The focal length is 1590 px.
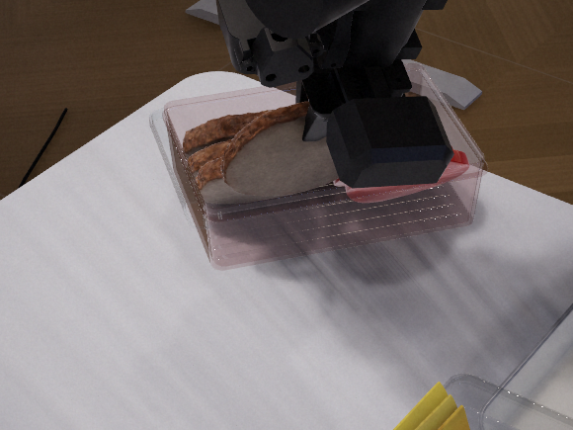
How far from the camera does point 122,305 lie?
99.6 cm

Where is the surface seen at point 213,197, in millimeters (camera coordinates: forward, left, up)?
(1046, 48, 12)

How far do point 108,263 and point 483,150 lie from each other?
5.368 ft

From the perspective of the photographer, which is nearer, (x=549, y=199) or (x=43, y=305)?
(x=43, y=305)

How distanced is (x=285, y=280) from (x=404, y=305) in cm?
7.9

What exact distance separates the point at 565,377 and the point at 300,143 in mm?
209

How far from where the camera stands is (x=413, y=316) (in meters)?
0.984

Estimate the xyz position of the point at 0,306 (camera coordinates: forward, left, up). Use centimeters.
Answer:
(99.6, 17.9, -5.8)

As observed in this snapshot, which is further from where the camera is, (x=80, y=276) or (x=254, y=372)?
(x=80, y=276)

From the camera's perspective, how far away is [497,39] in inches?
113.79

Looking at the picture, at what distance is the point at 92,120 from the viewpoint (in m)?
2.688

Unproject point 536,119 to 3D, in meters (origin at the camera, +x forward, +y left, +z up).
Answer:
(2.676, -0.420, 0.161)

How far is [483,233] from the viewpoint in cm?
105.2

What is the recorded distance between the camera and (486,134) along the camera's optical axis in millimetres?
2639

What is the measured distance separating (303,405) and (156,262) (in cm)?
16.5

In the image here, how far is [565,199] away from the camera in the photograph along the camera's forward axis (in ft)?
8.172

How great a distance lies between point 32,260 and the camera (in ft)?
3.392

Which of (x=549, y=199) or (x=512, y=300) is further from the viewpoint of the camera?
(x=549, y=199)

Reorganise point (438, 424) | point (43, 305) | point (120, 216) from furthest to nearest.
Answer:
1. point (120, 216)
2. point (43, 305)
3. point (438, 424)

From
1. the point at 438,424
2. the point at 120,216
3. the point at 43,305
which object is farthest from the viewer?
the point at 120,216

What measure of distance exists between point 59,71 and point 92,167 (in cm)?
173.1

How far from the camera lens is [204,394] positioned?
0.930 meters

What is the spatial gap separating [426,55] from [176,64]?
446 millimetres
